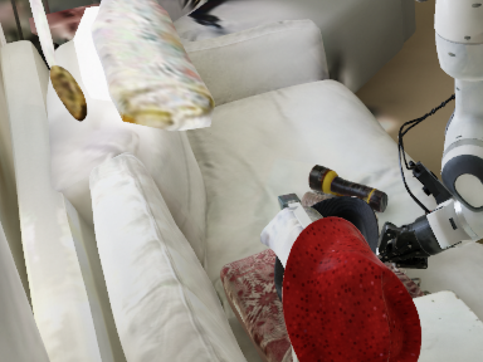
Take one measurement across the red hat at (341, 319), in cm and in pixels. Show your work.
Real size ≈ 15.7 cm
Edges: (294, 351), (401, 280)
Size in pixels = √((401 - 294)² + (351 - 280)²) = 128 px
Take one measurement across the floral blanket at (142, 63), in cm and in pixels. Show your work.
Real size ≈ 26.0 cm
Edges: (88, 92), (182, 42)
Size in pixels = √((182 - 88)² + (92 - 42)²) = 106 px
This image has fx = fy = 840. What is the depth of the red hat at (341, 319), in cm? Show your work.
Depth = focal length · real size / size in pixels = 840 · 15.7 / 128 = 103.0 cm
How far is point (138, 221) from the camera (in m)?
1.49
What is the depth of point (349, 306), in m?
1.01
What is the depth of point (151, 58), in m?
1.93
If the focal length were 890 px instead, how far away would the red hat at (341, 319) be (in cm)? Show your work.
Depth = focal length · real size / size in pixels = 890 · 15.7 / 128 = 109.2 cm
